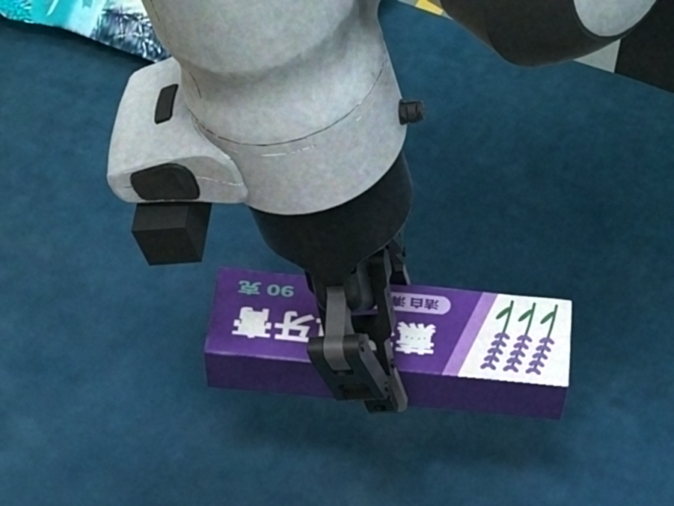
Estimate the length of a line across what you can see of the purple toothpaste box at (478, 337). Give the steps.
Physical size ≈ 6.2 cm
Opposite edges: (472, 411), (483, 291)
Size in pixels = √((483 − 472)² + (411 − 291)²) = 121 px
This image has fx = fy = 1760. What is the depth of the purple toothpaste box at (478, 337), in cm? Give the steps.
Depth = focal length × physical size ÷ size in pixels = 1760 × 6.2 ÷ 121 = 90.2 cm
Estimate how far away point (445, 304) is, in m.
0.908
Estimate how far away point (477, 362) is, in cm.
88.8
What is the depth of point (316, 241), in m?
0.785
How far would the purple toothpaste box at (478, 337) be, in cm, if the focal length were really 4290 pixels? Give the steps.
Depth = focal length × physical size ÷ size in pixels = 4290 × 6.2 ÷ 121 = 219.8 cm
